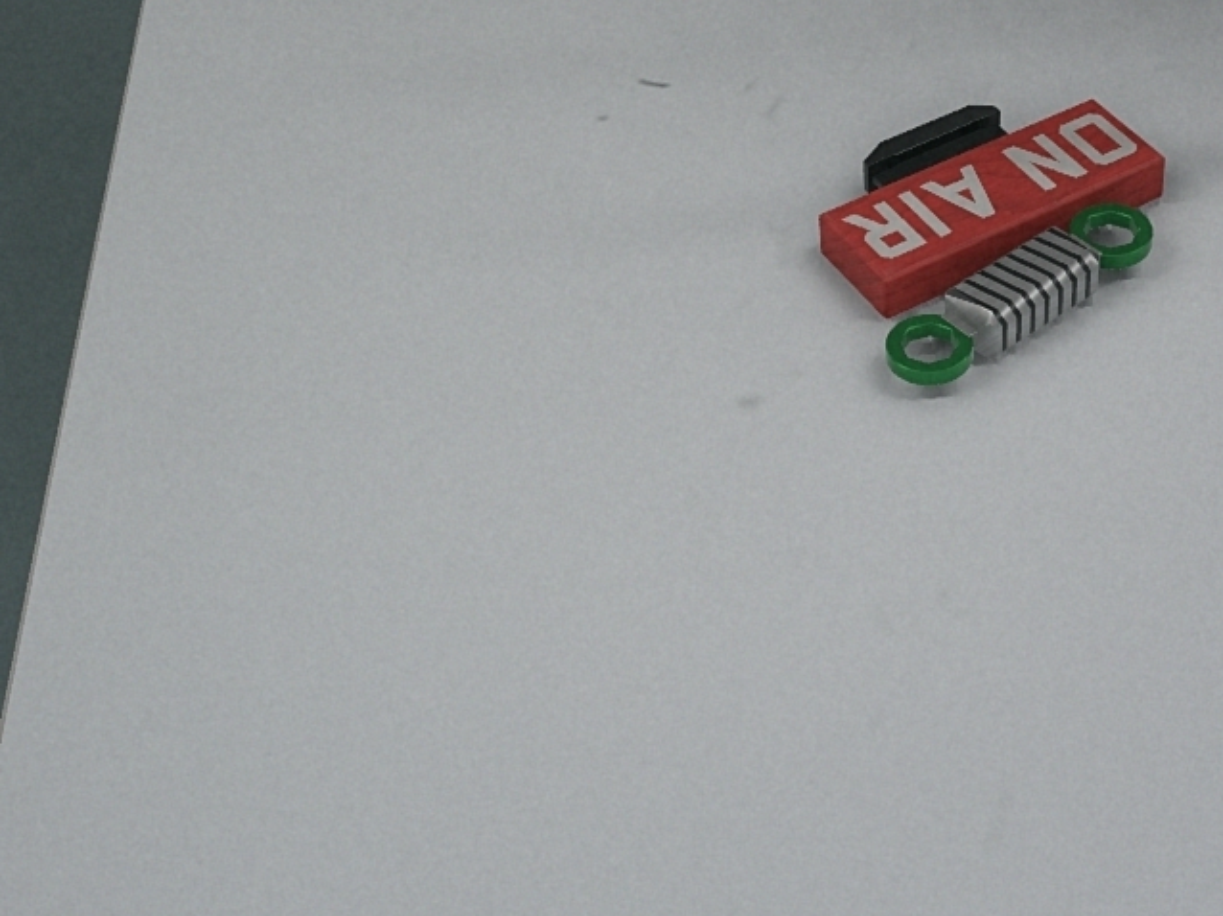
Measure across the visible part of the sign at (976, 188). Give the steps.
Actual size ≈ 7.5 cm
Edge pixels: (826, 256), (1123, 123)
Size in pixels = sqrt((1123 - 826)^2 + (256 - 123)^2) = 325 px
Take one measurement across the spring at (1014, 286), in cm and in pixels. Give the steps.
Actual size ≈ 1.7 cm
Edge pixels: (997, 258), (1040, 327)
Size in pixels = sqrt((1040 - 997)^2 + (327 - 258)^2) = 81 px
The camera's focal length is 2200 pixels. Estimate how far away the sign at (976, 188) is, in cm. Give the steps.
Depth = focal length * actual size / size in pixels = 2200 * 7.5 / 325 = 50.8 cm
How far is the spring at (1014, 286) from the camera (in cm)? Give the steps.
Depth = focal length * actual size / size in pixels = 2200 * 1.7 / 81 = 46.2 cm
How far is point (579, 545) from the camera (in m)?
0.429
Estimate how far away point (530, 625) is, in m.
0.415
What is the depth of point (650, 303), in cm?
47.9
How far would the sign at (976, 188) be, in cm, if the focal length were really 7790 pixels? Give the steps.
Depth = focal length * actual size / size in pixels = 7790 * 7.5 / 325 = 179.8 cm
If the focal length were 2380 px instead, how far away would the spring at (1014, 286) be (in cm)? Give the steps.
Depth = focal length * actual size / size in pixels = 2380 * 1.7 / 81 = 50.0 cm
